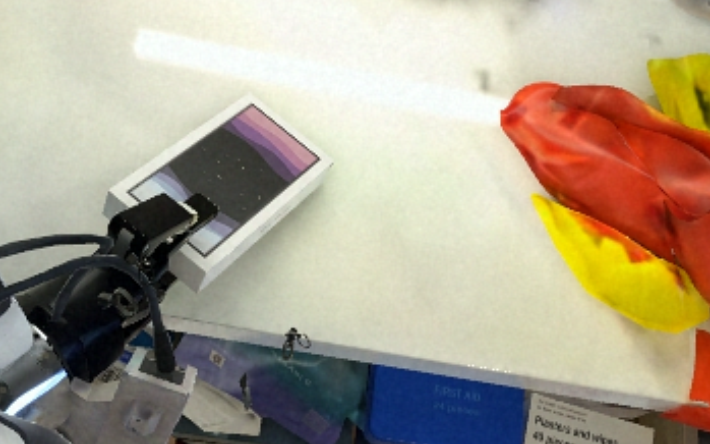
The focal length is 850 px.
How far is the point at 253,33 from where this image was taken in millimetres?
796

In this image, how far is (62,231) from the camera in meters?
0.683

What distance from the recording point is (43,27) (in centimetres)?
75.5

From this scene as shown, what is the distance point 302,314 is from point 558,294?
0.228m

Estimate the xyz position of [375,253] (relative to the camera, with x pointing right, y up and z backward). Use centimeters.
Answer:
(1.7, -2.8, -73.1)

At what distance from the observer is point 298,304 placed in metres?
0.698

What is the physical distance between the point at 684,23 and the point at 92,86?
1.949ft

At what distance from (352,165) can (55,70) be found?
0.272 meters

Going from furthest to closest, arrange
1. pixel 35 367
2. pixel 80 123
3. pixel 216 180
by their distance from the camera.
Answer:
pixel 80 123
pixel 216 180
pixel 35 367

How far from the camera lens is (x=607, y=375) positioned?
728 millimetres

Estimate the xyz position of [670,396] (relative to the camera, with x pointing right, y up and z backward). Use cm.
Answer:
(27.0, -15.0, -73.2)

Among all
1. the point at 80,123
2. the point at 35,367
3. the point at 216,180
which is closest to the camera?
the point at 35,367

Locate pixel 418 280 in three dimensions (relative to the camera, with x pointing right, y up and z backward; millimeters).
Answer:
(54, -50, -729)

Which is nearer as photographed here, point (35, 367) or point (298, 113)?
point (35, 367)

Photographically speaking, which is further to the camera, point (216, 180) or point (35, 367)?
point (216, 180)

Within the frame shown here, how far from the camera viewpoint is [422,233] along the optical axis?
74.7 cm

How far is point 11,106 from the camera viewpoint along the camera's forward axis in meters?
0.718

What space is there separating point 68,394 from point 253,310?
23.1cm

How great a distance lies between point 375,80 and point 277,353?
27.4 cm

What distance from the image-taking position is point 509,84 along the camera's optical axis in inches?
32.65

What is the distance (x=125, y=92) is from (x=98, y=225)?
12.7cm

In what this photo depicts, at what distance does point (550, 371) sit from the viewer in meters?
0.719
